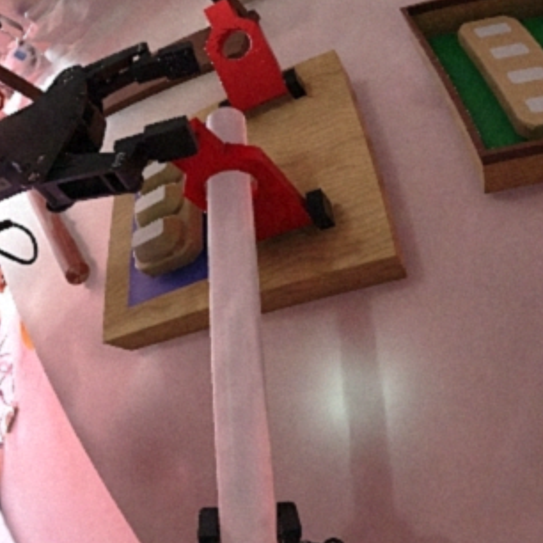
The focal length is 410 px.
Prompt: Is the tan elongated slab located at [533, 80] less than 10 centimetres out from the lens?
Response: no

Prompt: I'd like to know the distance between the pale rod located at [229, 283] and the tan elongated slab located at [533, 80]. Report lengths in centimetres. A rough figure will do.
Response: They're about 25 centimetres apart.

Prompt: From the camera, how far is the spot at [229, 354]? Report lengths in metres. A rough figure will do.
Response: It's 0.16 metres away.

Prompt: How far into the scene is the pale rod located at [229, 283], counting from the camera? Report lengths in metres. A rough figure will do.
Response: It's roughly 0.17 metres from the lens.

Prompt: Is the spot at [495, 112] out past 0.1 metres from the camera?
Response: yes

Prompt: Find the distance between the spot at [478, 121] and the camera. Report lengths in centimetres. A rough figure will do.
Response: I'd estimate 26 centimetres.

